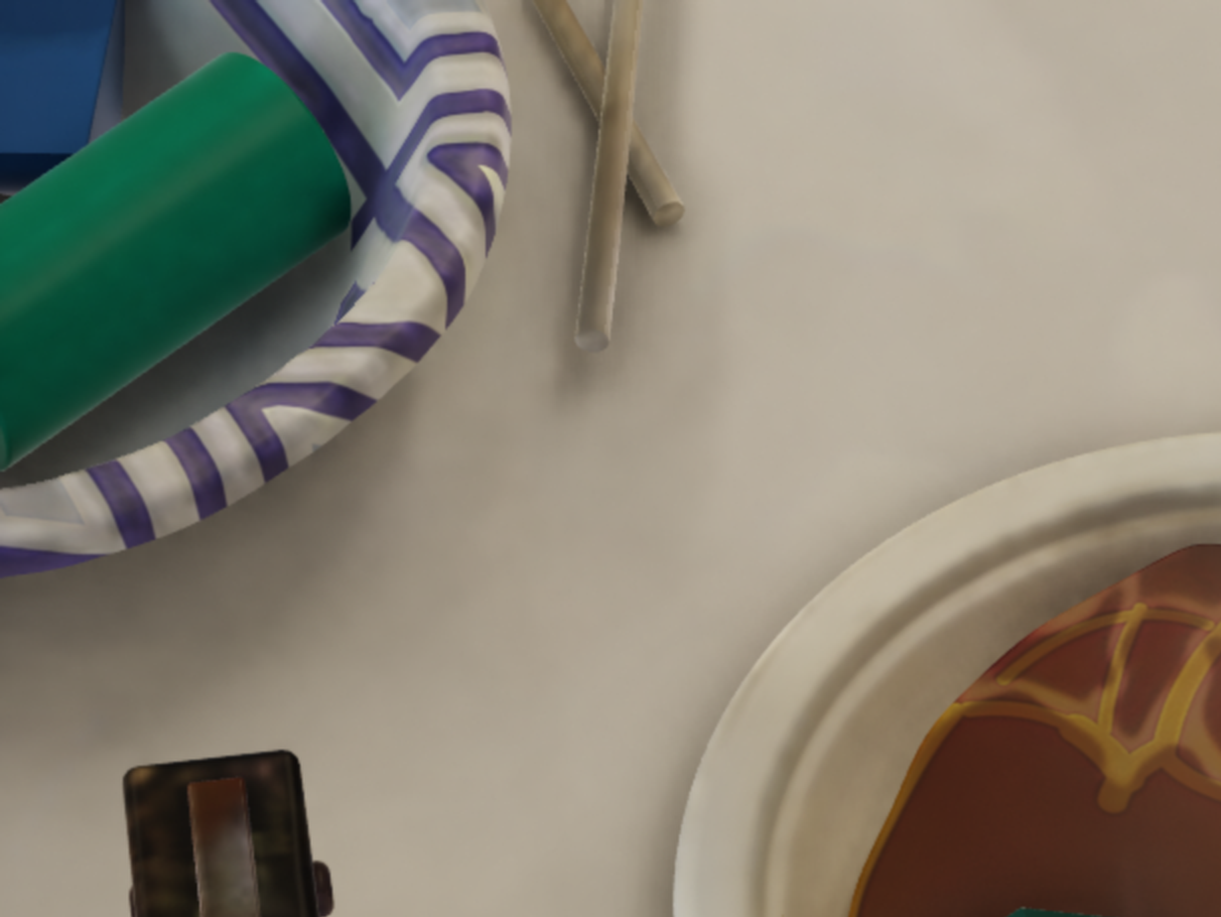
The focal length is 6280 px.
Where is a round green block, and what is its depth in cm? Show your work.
Location: (103, 216)
Edges: (64, 161), (190, 340)
Size in the image = sqrt((190 - 64)^2 + (340 - 161)^2) = 219 px
Actual size: about 2.9 cm
Distance = focal length * actual size / size in the image = 6280 * 2.9 / 219 = 83.2 cm
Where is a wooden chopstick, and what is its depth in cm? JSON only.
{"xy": [615, 85], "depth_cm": 86.9}
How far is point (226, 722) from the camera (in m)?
0.809
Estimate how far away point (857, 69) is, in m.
0.883
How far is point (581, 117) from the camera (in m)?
0.878
